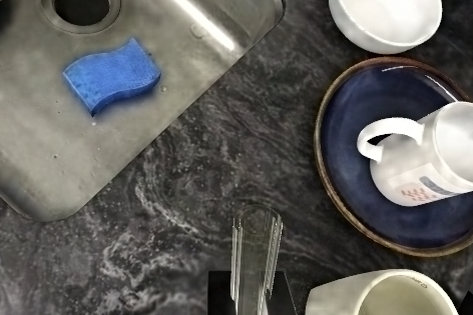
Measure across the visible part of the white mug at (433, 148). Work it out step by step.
Physical span ~ 8.0 cm
Endpoints: (425, 116), (446, 197)
Span in the image = sqrt((446 - 425)**2 + (197 - 116)**2) = 84 px
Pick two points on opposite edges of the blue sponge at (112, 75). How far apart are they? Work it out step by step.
Physical span ~ 11.5 cm
Endpoints: (75, 93), (149, 58)
Span in the image = sqrt((149 - 75)**2 + (93 - 58)**2) = 82 px
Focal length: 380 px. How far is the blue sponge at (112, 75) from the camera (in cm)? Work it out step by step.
Depth = focal length * physical span / span in the image = 380 * 11.5 / 82 = 53.3 cm
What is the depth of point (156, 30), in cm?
59.0
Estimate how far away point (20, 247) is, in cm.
34.0
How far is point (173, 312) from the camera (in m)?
0.352
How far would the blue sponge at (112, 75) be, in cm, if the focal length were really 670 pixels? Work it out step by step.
Depth = focal length * physical span / span in the image = 670 * 11.5 / 82 = 94.0 cm
